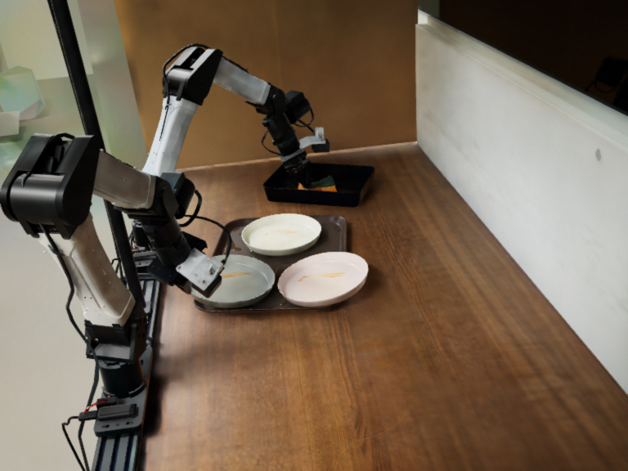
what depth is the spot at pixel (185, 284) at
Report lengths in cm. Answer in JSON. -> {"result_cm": 121.2}
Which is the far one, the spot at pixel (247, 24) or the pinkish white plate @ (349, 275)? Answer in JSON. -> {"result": "spot at pixel (247, 24)"}
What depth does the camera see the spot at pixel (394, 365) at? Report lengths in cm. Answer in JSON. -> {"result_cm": 112.7}
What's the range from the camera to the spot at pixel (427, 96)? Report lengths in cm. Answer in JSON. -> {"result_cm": 190.1}
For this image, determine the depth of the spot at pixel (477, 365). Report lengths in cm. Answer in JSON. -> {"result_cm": 111.0}
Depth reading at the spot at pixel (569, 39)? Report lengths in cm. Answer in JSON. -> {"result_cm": 113.9}
